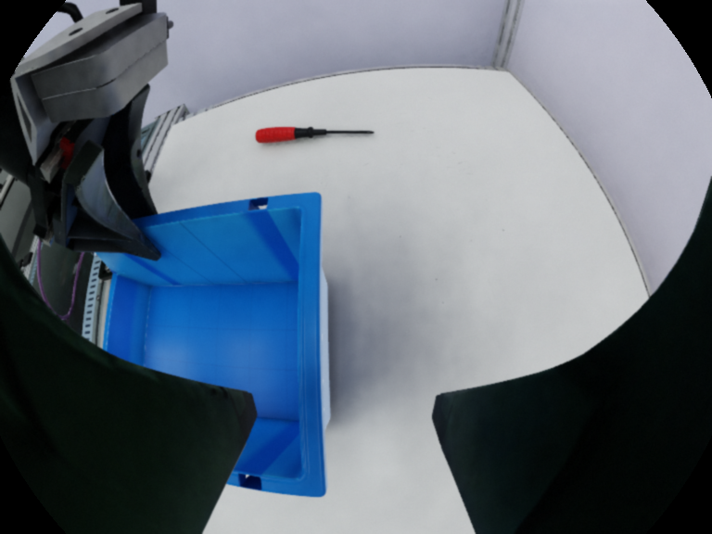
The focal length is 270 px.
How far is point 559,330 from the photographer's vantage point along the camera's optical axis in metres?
0.220

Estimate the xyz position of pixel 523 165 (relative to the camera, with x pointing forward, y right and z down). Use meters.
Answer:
(0.301, 0.226, -0.137)

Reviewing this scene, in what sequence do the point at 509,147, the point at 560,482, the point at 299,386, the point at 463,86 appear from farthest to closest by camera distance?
the point at 463,86 → the point at 509,147 → the point at 299,386 → the point at 560,482

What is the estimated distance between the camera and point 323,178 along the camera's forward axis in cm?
31.0

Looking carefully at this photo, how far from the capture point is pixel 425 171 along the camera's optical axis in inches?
11.93

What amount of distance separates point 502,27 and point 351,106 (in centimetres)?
42.5

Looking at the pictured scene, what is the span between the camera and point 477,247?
0.261 meters

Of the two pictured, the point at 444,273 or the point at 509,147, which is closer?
the point at 444,273

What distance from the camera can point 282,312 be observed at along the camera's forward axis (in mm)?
227

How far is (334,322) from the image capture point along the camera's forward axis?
9.64 inches

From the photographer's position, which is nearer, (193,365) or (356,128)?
(193,365)

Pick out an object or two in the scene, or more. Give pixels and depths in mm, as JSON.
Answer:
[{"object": "screwdriver", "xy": [268, 133], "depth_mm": 325}]

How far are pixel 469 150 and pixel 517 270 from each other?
0.560ft

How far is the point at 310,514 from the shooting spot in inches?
6.87

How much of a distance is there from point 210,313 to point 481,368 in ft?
0.838

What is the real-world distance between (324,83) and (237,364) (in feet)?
1.474

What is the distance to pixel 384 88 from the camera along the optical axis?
0.380 m

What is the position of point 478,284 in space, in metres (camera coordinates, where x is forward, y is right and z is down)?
(0.247, 0.120, 0.017)
